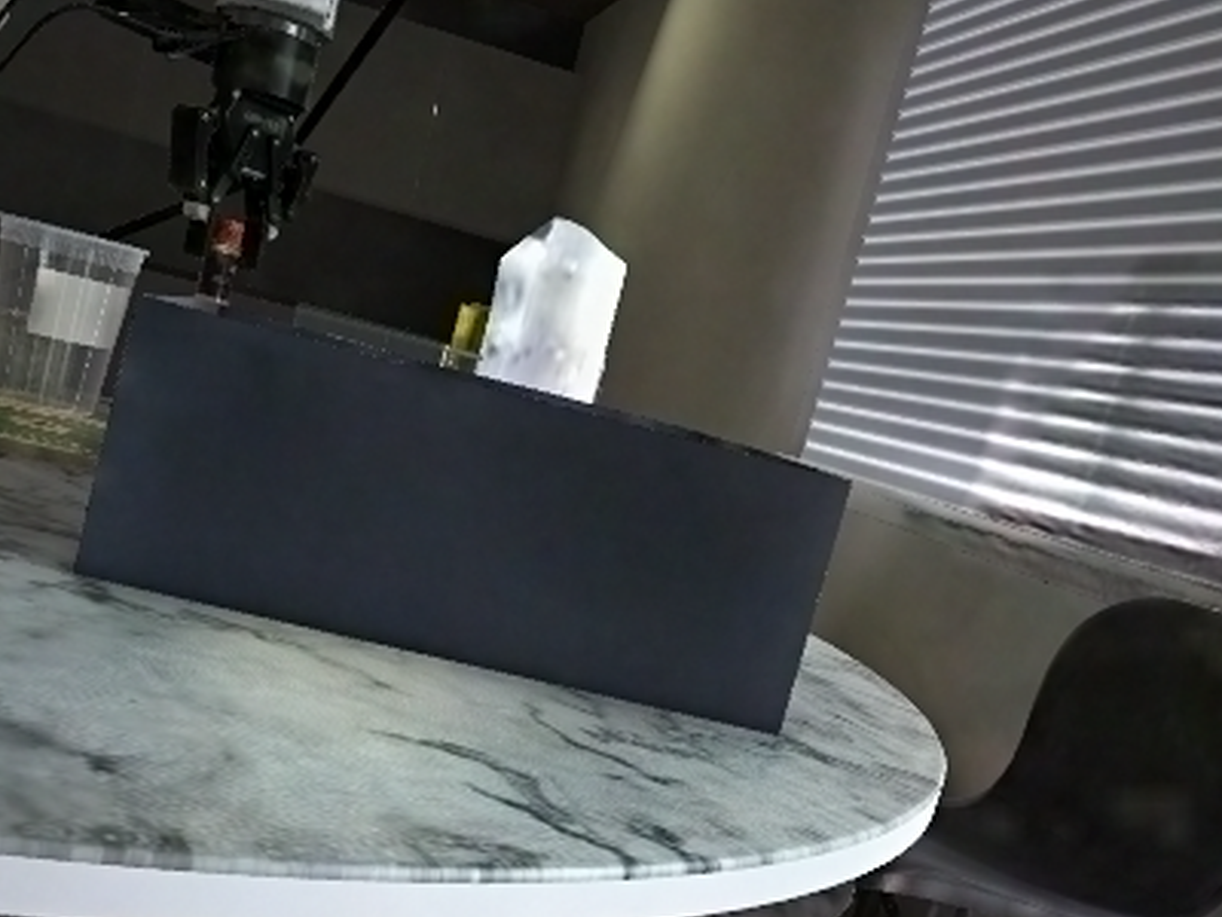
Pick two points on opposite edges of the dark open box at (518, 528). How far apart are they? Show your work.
Real size ≈ 30.6 cm
Opposite edges: (104, 428), (818, 602)
Size in the image = √((818 - 104)² + (602 - 428)²) = 735 px
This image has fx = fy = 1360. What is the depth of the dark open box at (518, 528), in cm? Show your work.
Distance from the camera = focal length · real size / size in the image = 1360 · 30.6 / 735 = 56.6 cm
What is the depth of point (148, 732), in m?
0.387
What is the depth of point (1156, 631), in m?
1.692
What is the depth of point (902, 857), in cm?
143.0
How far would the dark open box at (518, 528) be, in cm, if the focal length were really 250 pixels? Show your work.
Distance from the camera = focal length · real size / size in the image = 250 · 30.6 / 735 = 10.4 cm
